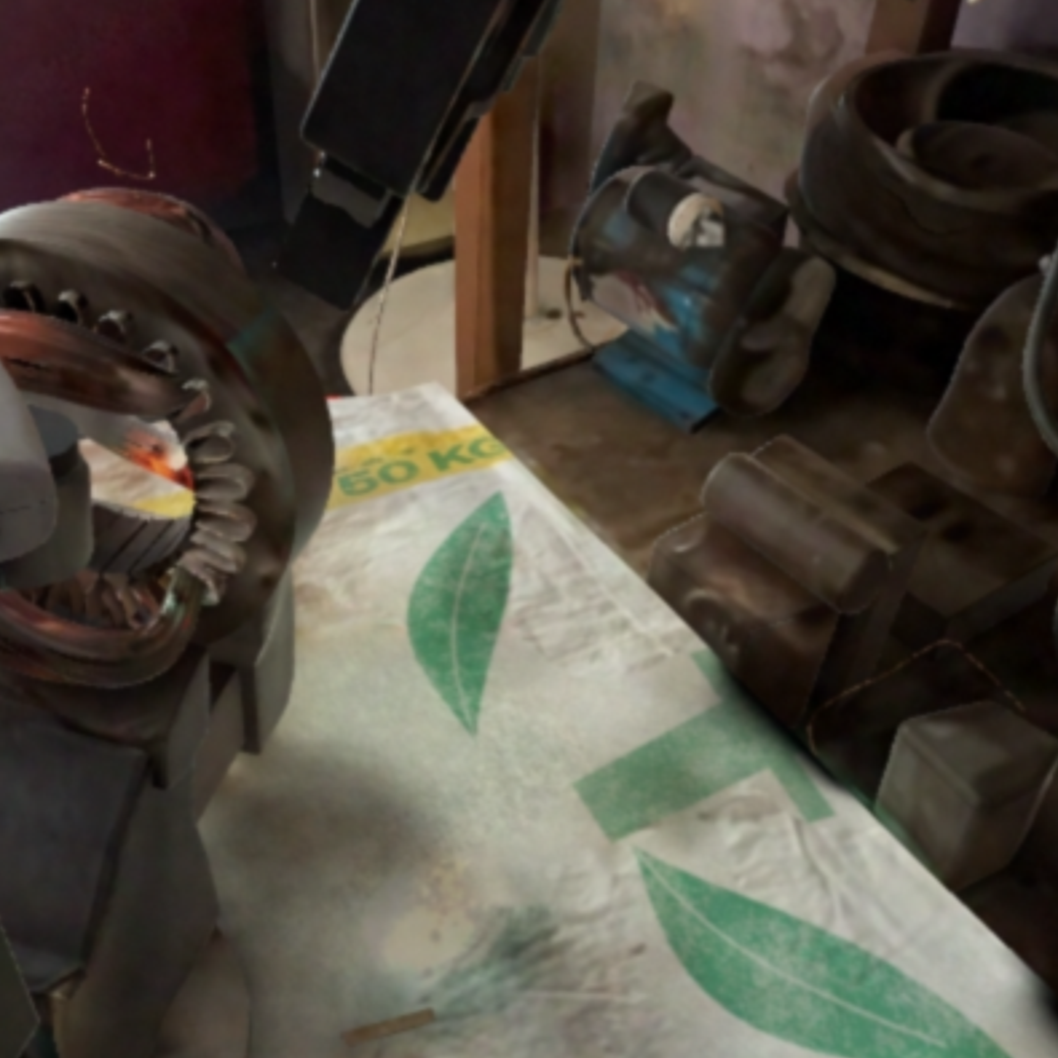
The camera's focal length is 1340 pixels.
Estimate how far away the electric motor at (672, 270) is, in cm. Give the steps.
Real size: about 21.5 cm
Opposite edges: (589, 191), (795, 387)
Size in the image = sqrt((795 - 589)^2 + (387 - 191)^2) = 284 px
Depth = focal length * real size / size in the image = 1340 * 21.5 / 284 = 101.4 cm
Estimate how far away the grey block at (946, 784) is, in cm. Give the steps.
Real size: about 8.2 cm
Opposite edges: (889, 755), (1030, 826)
Size in the image = sqrt((1030 - 889)^2 + (826 - 755)^2) = 158 px
Depth = focal length * real size / size in the image = 1340 * 8.2 / 158 = 69.5 cm
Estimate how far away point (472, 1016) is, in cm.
52.6
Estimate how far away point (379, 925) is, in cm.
55.3
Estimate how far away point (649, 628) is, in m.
0.711
